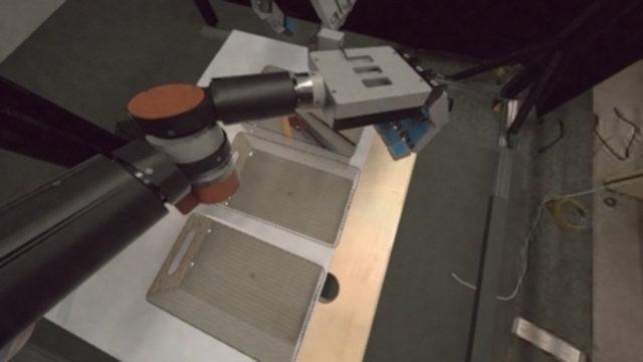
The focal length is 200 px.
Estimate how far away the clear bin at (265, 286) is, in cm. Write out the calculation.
Real size ≈ 27.6 cm
Edge pixels: (165, 259), (309, 319)
Size in pixels = √((309 - 165)² + (319 - 259)²) = 156 px
Distance = focal length · real size / size in pixels = 200 · 27.6 / 156 = 35.4 cm
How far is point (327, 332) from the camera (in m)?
0.39
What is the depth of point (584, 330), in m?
0.89
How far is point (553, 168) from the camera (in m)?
1.12
